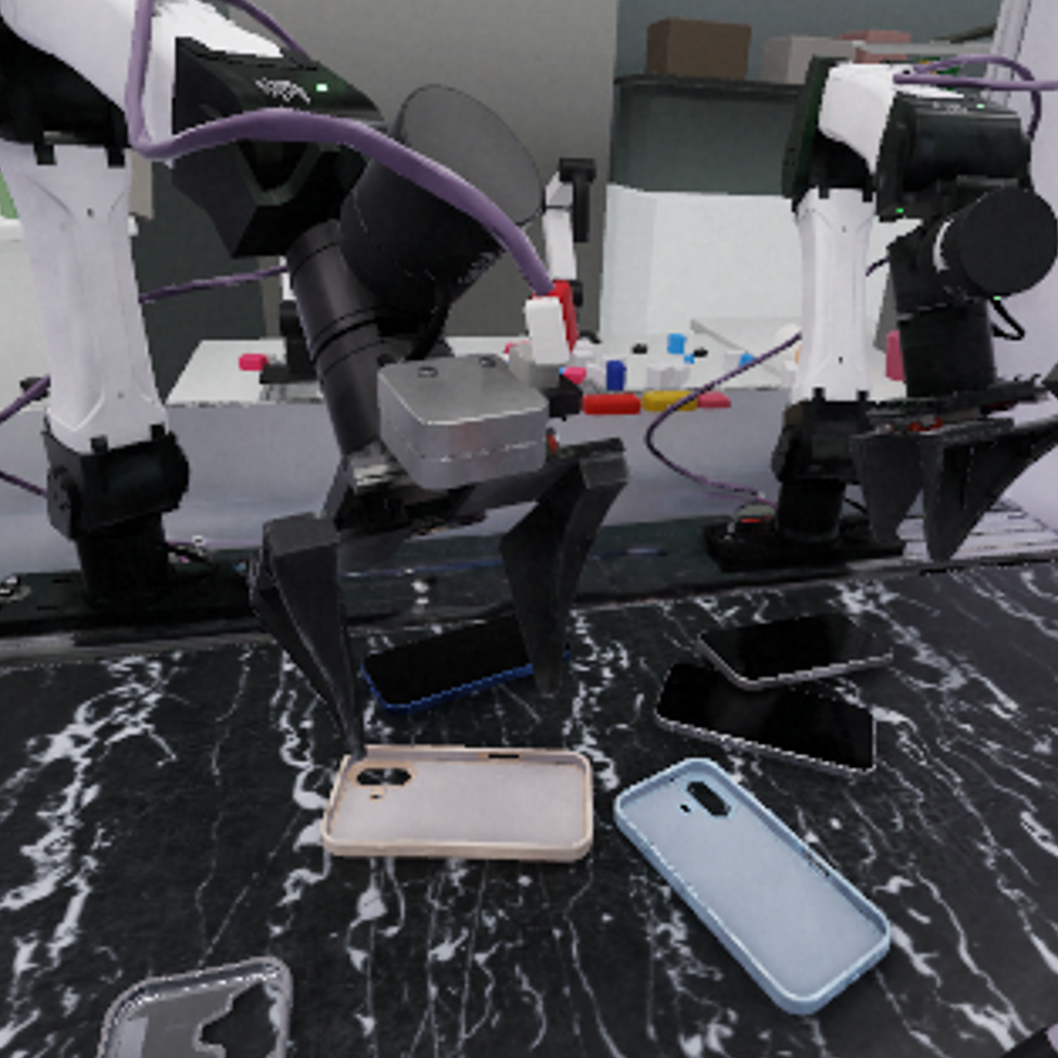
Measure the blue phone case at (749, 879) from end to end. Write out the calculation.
Real span ≈ 15.5 cm
Endpoints: (648, 778), (852, 982)
Apparent span = √((852 - 648)² + (982 - 778)²) = 288 px
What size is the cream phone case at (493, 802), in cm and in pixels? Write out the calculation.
Real span ≈ 15.5 cm
Endpoints: (330, 798), (592, 806)
Apparent span = √((592 - 330)² + (806 - 798)²) = 262 px
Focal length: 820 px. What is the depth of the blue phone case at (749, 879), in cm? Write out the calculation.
Depth = focal length × real span / apparent span = 820 × 15.5 / 288 = 44.1 cm
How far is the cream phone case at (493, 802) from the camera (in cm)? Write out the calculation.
Depth = focal length × real span / apparent span = 820 × 15.5 / 262 = 48.5 cm
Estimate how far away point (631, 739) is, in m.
0.547
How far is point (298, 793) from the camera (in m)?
0.489
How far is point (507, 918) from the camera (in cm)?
42.0
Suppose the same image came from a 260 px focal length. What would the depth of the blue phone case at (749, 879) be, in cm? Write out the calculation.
Depth = focal length × real span / apparent span = 260 × 15.5 / 288 = 14.0 cm
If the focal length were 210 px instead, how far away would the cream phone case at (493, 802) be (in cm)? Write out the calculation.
Depth = focal length × real span / apparent span = 210 × 15.5 / 262 = 12.4 cm
